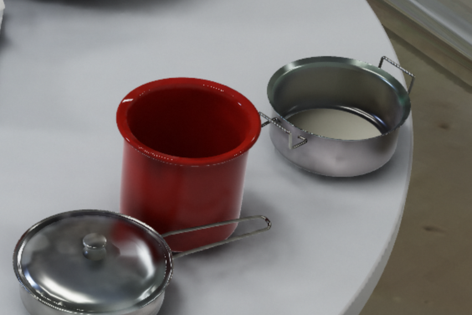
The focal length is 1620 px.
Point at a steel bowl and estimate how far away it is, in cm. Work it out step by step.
Pixel: (345, 131)
Endpoints: (262, 116), (408, 116)
Size in pixels = 408 - 262 = 146 px
True size ≈ 10.3 cm
Depth = focal length * true size / size in pixels = 1620 * 10.3 / 146 = 114.3 cm
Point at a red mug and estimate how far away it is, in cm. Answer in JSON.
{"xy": [168, 165], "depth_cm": 99.3}
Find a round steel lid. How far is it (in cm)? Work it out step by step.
Pixel: (86, 246)
Endpoints: (14, 259), (172, 269)
Size in pixels = sqrt((172 - 14)^2 + (269 - 259)^2) = 158 px
True size ≈ 9.6 cm
Depth = focal length * true size / size in pixels = 1620 * 9.6 / 158 = 98.4 cm
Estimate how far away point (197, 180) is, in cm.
99.9
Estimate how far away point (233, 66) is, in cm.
121.0
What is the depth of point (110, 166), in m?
1.107
